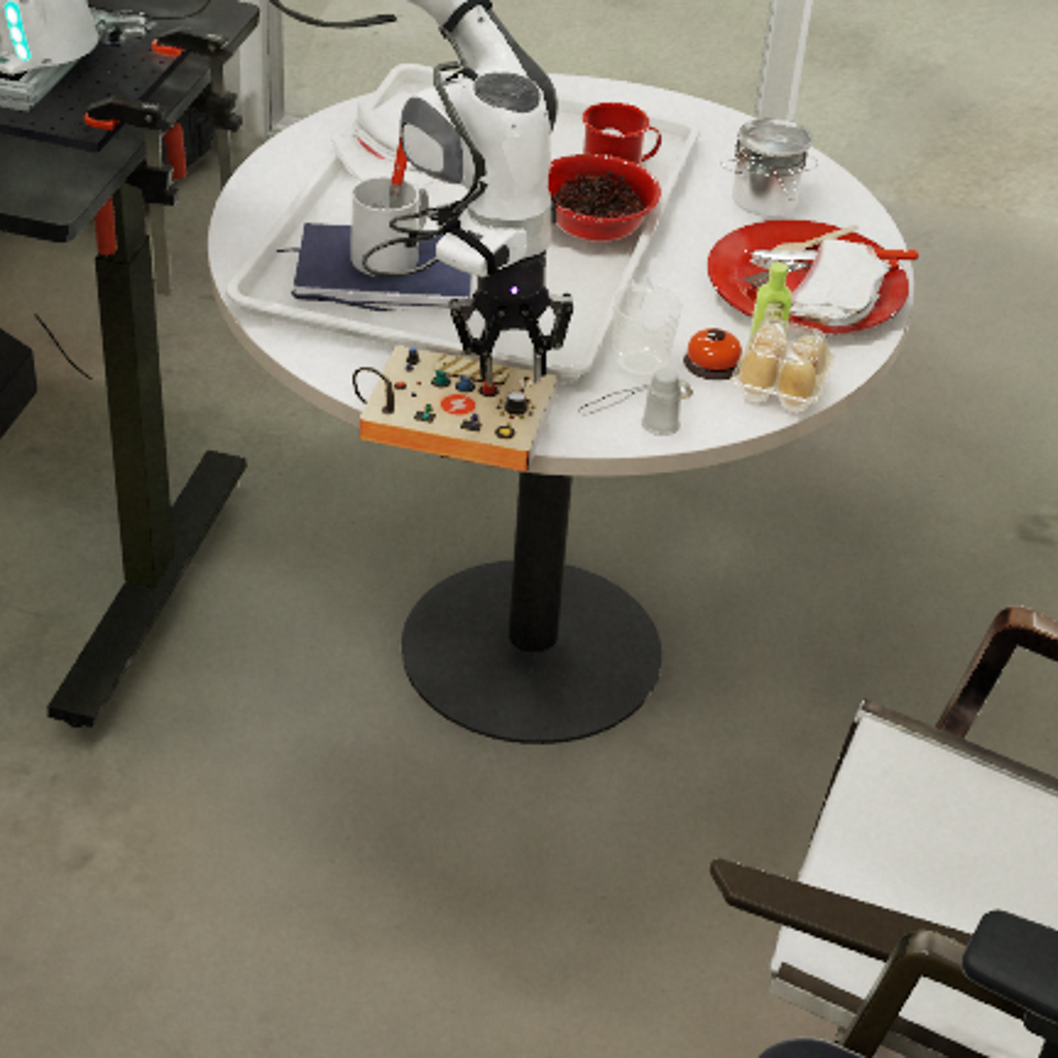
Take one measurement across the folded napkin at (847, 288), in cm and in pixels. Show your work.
Real span ≈ 9.5 cm
Endpoints: (808, 273), (876, 299)
Span in pixels = √((876 - 808)² + (299 - 273)²) = 73 px
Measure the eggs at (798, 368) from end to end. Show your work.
Real span ≈ 11.0 cm
Endpoints: (742, 354), (829, 376)
Span in pixels = √((829 - 742)² + (376 - 354)²) = 90 px
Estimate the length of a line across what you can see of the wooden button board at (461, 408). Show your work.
Real span ≈ 20.0 cm
Endpoints: (372, 391), (545, 424)
Span in pixels = √((545 - 372)² + (424 - 391)²) = 176 px
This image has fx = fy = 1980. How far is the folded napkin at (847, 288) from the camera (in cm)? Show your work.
Distance from the camera = focal length × real span / span in pixels = 1980 × 9.5 / 73 = 257.7 cm
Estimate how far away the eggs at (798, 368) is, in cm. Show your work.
Distance from the camera = focal length × real span / span in pixels = 1980 × 11.0 / 90 = 242.0 cm
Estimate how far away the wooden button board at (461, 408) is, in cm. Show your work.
Distance from the camera = focal length × real span / span in pixels = 1980 × 20.0 / 176 = 225.0 cm
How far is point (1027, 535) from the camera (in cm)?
334.9
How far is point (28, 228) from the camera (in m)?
2.244
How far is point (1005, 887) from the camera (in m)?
2.252
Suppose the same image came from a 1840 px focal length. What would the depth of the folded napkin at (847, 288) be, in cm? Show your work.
Distance from the camera = focal length × real span / span in pixels = 1840 × 9.5 / 73 = 239.5 cm
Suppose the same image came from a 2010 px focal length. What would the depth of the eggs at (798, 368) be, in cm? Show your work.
Distance from the camera = focal length × real span / span in pixels = 2010 × 11.0 / 90 = 245.7 cm
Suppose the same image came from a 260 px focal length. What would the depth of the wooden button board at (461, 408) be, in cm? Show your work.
Distance from the camera = focal length × real span / span in pixels = 260 × 20.0 / 176 = 29.5 cm
